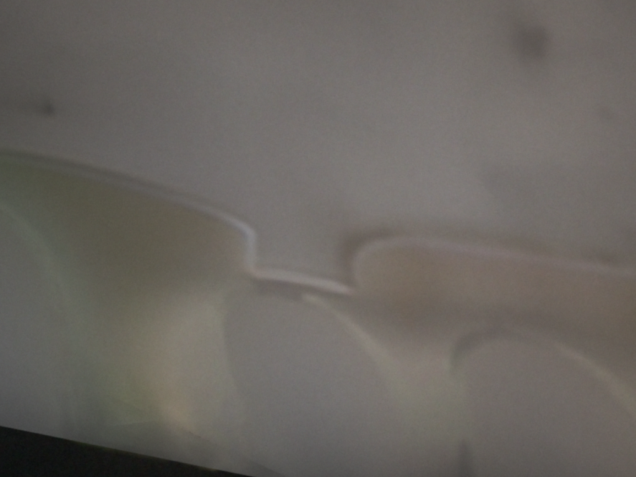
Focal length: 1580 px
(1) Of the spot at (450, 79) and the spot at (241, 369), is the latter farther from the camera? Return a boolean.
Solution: True
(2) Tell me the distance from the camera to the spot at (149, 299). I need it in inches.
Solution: 25.4 inches
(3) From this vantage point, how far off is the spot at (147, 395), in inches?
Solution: 26.5 inches
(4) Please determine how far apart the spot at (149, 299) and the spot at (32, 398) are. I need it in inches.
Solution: 3.7 inches
